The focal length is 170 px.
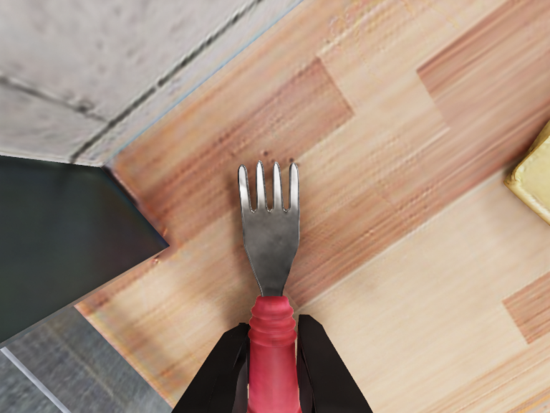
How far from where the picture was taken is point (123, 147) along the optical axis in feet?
0.252

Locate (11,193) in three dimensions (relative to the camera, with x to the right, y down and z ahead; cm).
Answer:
(-7.0, -0.3, 4.6)

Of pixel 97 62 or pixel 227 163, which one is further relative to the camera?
pixel 227 163

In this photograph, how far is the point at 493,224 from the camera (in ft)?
0.273

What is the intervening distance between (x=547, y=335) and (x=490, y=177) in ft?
0.306

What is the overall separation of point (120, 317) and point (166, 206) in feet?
0.208

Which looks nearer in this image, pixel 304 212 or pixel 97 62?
pixel 97 62

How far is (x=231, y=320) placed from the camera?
8.8cm

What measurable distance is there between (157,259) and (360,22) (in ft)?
0.459

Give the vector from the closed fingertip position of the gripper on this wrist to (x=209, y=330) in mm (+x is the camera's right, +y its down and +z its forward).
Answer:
(-33, -2, 10)

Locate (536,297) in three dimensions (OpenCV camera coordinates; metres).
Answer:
(0.135, 0.047, 0.088)

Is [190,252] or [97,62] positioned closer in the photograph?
[97,62]

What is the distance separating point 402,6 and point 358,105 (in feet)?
0.139

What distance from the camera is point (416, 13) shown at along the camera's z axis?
72 mm

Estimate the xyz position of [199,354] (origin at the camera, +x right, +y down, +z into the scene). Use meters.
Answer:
(-0.040, 0.078, 0.091)

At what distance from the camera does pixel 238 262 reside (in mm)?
85

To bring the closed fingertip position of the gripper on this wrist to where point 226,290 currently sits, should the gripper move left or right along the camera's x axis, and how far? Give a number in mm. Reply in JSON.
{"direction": "left", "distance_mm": 24}

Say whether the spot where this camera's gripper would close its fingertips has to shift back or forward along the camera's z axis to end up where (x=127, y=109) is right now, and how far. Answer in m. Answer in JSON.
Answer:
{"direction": "back", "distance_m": 0.017}

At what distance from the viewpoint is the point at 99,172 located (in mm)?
76

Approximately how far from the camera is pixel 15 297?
0.035 meters

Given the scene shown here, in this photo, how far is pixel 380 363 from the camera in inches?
3.62

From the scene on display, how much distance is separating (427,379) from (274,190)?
5.23 inches

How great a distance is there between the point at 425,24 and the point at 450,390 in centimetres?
18.3

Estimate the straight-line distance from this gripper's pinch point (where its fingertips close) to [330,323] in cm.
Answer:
3.2

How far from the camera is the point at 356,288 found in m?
0.087
